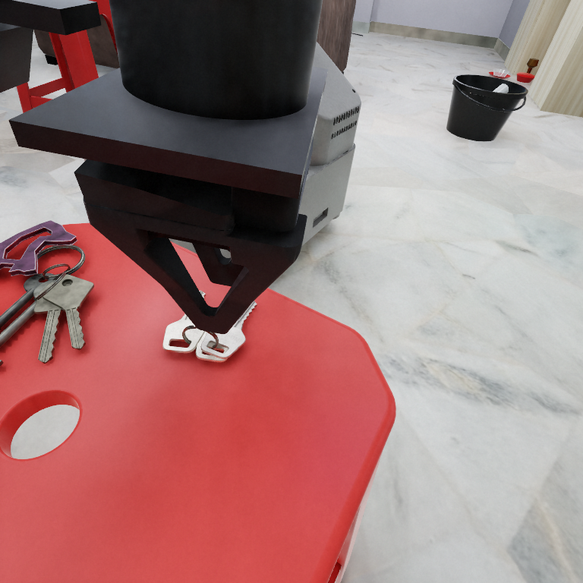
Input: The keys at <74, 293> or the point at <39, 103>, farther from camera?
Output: the point at <39, 103>
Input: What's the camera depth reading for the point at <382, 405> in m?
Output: 0.187 metres
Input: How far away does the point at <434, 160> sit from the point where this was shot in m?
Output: 1.573 metres
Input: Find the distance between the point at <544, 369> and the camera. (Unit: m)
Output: 0.782 metres
